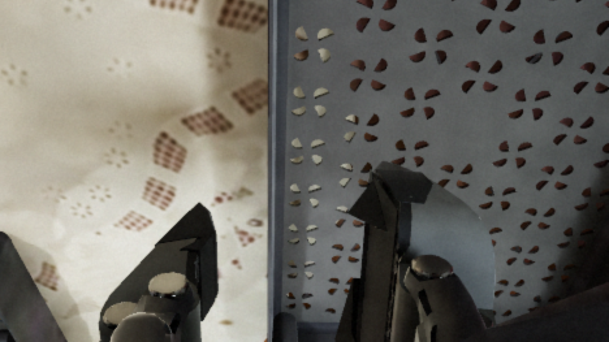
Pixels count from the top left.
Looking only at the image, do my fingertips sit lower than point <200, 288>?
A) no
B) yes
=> A)
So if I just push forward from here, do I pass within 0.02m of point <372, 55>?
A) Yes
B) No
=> B)
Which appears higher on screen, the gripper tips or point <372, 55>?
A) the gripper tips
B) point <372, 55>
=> B)
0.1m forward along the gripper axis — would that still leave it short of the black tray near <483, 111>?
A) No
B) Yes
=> A)
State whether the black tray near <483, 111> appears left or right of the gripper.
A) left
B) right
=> B)
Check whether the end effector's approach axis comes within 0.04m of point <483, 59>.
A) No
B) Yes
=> A)
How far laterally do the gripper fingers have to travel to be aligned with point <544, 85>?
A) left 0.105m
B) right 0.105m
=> B)
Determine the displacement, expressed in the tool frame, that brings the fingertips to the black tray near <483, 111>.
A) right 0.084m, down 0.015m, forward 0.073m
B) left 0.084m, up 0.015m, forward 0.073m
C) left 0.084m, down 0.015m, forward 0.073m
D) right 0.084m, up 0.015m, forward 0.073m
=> D)
